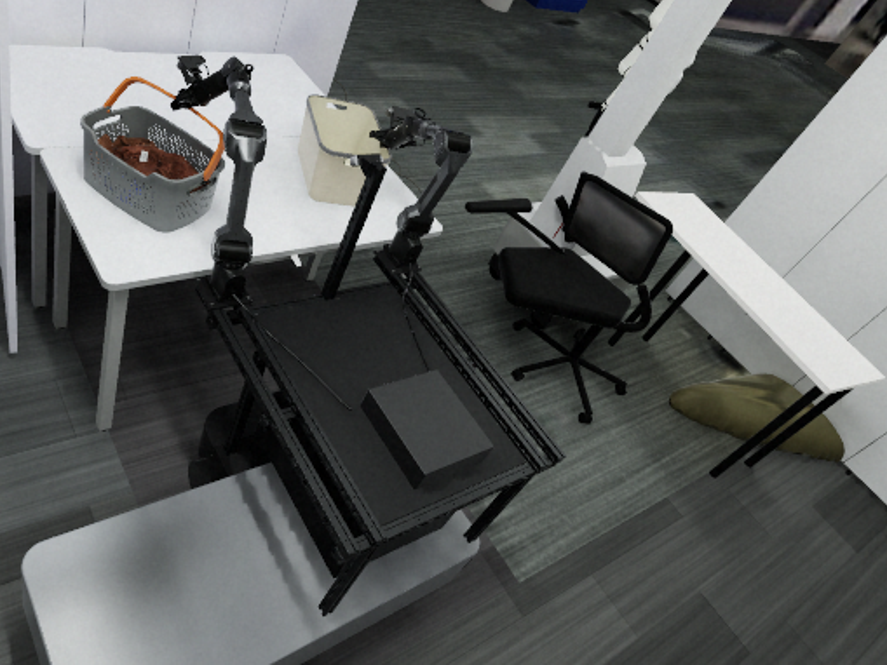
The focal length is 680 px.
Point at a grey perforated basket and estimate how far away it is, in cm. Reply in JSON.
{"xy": [180, 192], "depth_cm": 185.9}
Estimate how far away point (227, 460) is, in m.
2.08
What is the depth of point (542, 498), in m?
2.70
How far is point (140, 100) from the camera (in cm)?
238.2
